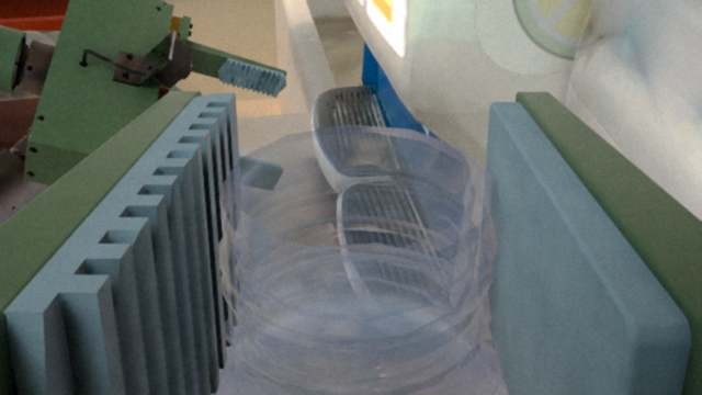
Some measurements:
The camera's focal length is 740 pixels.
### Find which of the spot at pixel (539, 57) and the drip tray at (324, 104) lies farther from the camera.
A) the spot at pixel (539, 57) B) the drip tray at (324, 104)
B)

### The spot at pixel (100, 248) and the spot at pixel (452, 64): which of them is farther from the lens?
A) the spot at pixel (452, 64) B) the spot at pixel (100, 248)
A)

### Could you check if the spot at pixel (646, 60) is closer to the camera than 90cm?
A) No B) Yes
B)

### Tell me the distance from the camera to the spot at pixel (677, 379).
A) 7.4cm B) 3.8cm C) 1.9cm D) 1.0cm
B)

